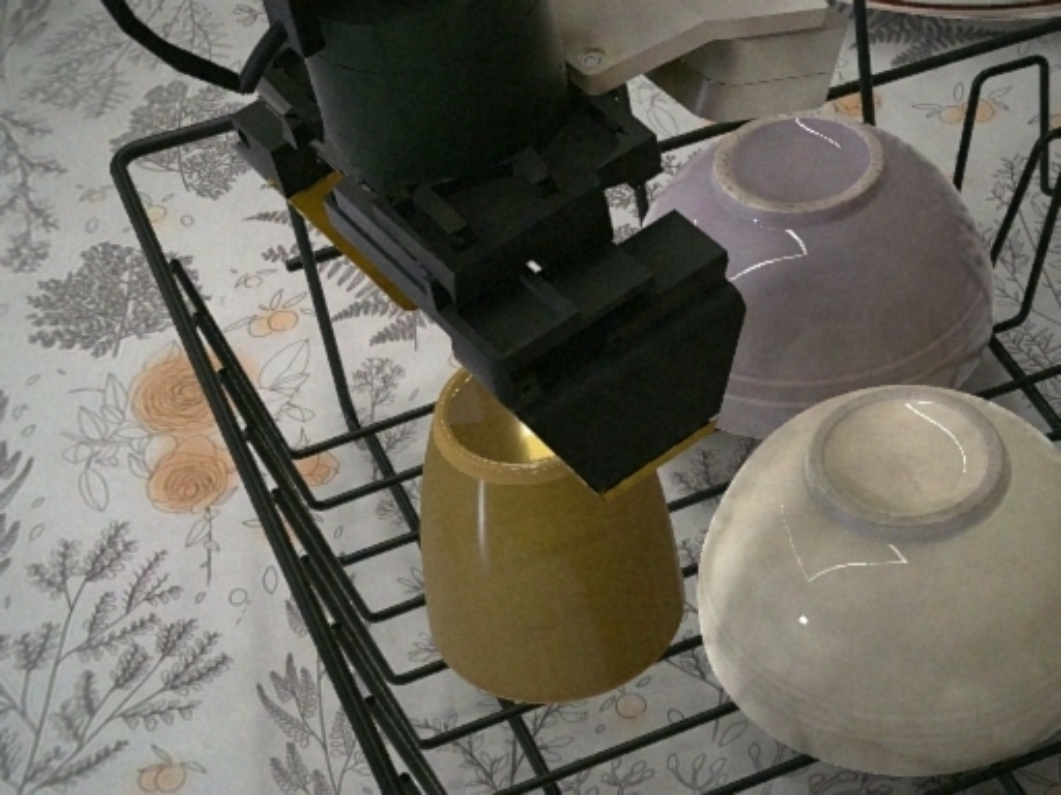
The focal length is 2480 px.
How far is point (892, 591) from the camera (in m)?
0.63
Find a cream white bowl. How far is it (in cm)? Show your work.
Location: (867, 642)
Endpoints: (878, 387), (878, 773)
Span in pixels = 773 − 387 = 386 px
Actual span ≈ 10.2 cm
Depth = focal length × actual span / span in pixels = 2480 × 10.2 / 386 = 65.5 cm
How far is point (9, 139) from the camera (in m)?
0.94
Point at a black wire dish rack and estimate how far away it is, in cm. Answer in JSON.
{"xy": [330, 580], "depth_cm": 65.9}
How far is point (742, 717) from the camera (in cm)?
70.7
